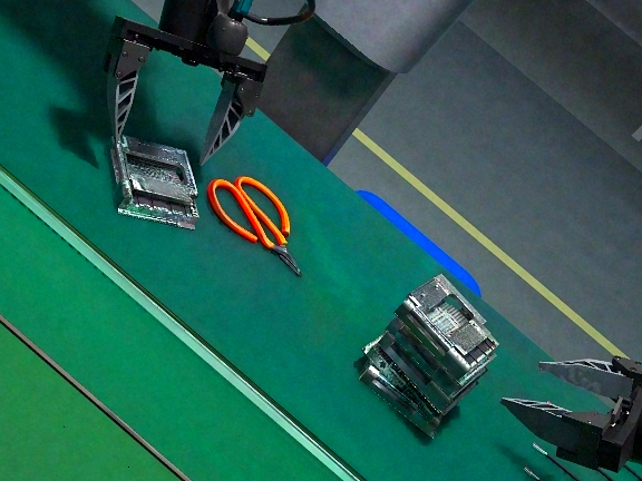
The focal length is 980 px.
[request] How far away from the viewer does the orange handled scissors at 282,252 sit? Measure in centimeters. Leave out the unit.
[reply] 92.0
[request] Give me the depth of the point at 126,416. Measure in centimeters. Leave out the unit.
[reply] 58.4
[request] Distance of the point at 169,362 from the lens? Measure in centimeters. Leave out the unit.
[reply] 63.3
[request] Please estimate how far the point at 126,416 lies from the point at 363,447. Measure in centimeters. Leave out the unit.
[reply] 28.0
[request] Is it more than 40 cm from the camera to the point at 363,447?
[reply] Yes
